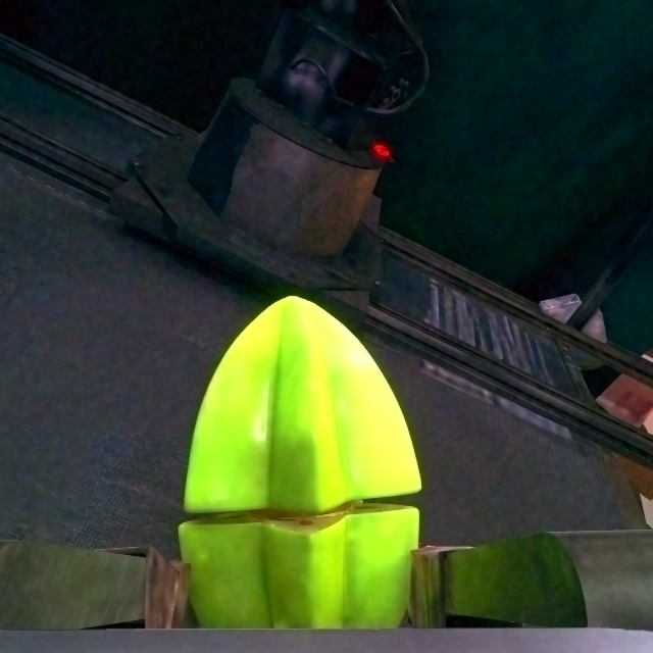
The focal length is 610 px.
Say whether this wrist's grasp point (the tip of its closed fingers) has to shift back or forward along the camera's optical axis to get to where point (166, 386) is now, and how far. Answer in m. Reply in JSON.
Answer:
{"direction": "forward", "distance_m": 0.178}

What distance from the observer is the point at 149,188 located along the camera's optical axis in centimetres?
40.8

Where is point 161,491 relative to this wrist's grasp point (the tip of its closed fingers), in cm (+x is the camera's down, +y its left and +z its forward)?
(1.6, 6.5, 12.4)

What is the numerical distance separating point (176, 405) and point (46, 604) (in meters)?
0.234

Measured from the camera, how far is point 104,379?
29.8 cm

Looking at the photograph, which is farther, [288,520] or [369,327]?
[369,327]

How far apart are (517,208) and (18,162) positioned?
459 mm

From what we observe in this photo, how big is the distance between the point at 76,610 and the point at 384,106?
384 millimetres

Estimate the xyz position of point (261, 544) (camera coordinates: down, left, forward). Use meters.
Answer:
(0.043, 0.013, 0.122)

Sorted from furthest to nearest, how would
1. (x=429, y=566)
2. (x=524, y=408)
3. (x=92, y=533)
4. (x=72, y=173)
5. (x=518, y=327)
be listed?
(x=518, y=327) → (x=524, y=408) → (x=72, y=173) → (x=92, y=533) → (x=429, y=566)

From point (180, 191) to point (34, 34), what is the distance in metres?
0.326

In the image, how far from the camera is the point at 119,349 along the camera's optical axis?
32.0 centimetres

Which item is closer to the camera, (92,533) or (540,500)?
(92,533)

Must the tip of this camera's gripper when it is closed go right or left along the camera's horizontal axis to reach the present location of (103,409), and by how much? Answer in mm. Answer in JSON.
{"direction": "left", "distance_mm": 98}

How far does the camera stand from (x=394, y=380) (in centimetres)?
42.0

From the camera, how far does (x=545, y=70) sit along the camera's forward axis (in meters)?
0.550

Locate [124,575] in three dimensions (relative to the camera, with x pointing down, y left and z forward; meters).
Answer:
(0.040, 0.032, 0.097)

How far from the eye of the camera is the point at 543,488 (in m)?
0.393

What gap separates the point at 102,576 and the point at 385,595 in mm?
61

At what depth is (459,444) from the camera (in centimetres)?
39.1

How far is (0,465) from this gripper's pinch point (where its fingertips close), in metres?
0.157

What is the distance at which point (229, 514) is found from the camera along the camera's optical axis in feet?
0.434

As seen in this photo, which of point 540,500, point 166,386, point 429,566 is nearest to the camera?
point 429,566

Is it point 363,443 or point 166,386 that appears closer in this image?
point 363,443

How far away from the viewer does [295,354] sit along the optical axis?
0.125m

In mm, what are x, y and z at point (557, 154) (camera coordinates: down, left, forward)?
(-165, -222, 588)

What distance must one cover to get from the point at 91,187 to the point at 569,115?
0.423 metres
